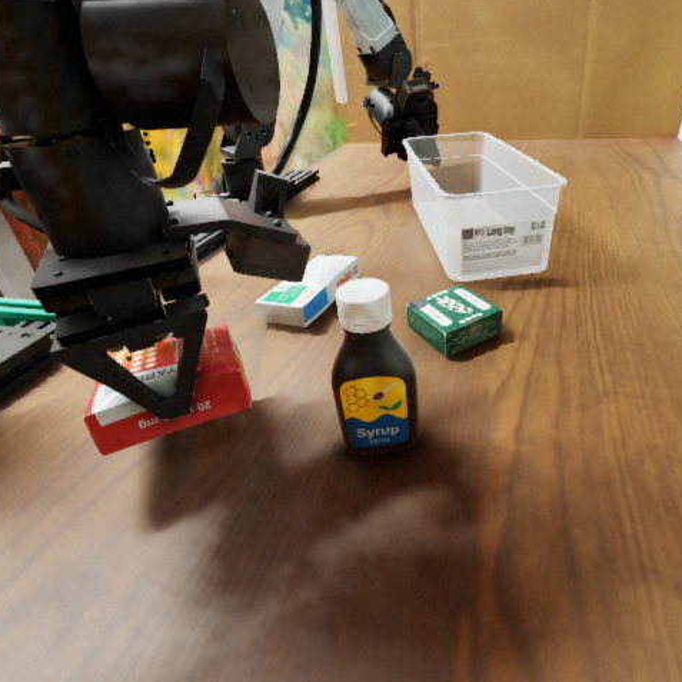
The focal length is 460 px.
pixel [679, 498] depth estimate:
9 inches.
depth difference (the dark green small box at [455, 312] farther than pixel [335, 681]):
7 inches.
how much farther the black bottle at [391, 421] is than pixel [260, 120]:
3 inches.
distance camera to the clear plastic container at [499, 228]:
17 inches.
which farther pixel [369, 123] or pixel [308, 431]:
Pixel [369, 123].
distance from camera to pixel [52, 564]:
11 inches.
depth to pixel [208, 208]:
11 inches.
